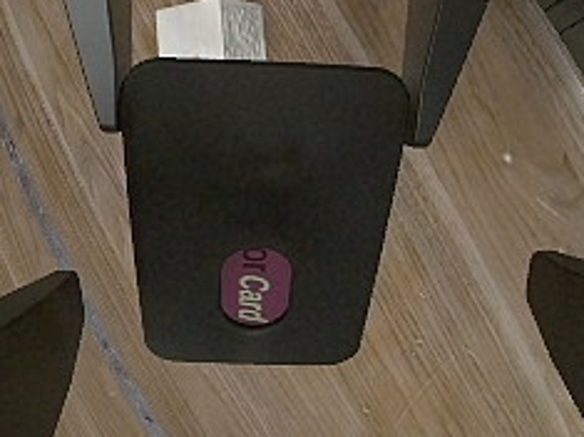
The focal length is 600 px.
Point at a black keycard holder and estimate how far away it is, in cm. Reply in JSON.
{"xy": [209, 184], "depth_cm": 14.0}
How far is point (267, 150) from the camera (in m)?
0.135
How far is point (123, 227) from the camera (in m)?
0.507
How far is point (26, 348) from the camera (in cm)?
8.1
